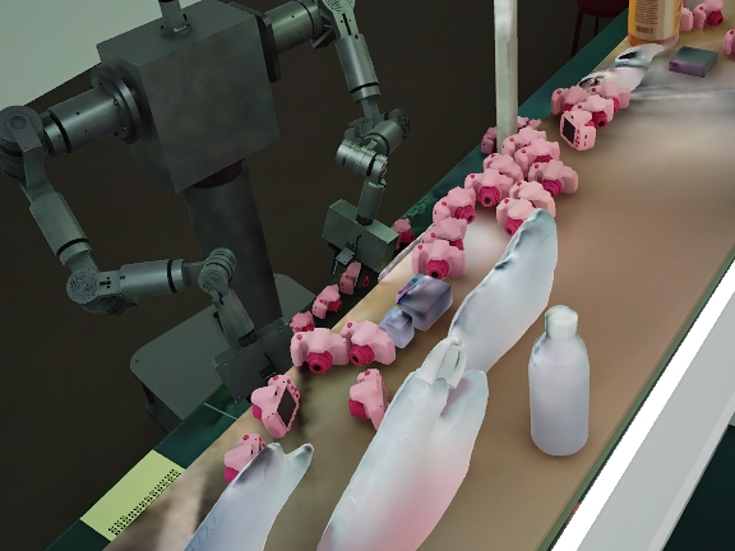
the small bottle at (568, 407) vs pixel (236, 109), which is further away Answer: pixel (236, 109)
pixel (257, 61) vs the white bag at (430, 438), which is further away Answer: pixel (257, 61)
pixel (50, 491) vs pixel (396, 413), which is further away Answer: pixel (50, 491)
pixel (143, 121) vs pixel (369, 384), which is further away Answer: pixel (143, 121)
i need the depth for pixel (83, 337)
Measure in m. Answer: 3.30
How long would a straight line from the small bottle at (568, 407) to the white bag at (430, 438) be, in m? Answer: 0.18
